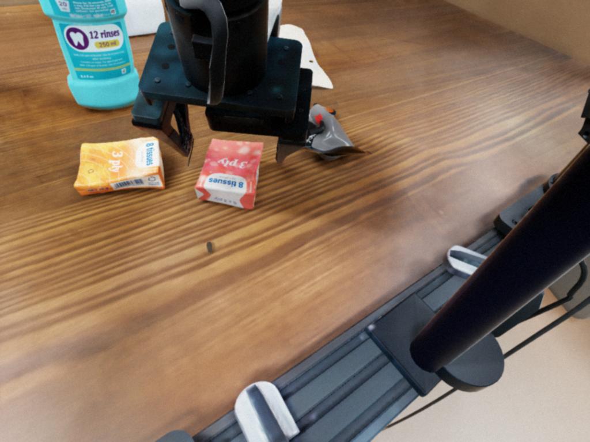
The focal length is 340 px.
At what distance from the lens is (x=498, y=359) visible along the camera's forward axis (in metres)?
0.22

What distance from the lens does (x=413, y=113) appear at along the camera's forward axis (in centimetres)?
49.4

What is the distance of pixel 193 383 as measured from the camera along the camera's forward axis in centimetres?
22.6

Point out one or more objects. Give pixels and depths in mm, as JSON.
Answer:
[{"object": "orange tissue pack", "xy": [98, 164], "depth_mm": 326}, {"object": "red tissue pack", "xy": [218, 178], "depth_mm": 317}]

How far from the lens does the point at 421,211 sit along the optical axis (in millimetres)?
361

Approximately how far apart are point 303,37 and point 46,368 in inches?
22.19

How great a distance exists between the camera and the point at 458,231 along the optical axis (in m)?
0.35

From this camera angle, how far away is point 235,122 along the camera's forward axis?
0.759 ft

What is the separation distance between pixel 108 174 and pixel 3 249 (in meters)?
0.10

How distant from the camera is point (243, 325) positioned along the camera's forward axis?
0.26 m

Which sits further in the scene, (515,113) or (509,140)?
(515,113)

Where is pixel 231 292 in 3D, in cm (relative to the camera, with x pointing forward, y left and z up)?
(27.3, 5.1, -5.7)

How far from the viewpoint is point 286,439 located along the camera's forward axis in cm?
18.3

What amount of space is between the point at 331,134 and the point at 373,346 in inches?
9.36

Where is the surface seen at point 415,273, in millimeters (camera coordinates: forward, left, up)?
(307, -110, -47)

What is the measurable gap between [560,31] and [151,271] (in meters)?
0.94

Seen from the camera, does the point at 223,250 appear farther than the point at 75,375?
Yes
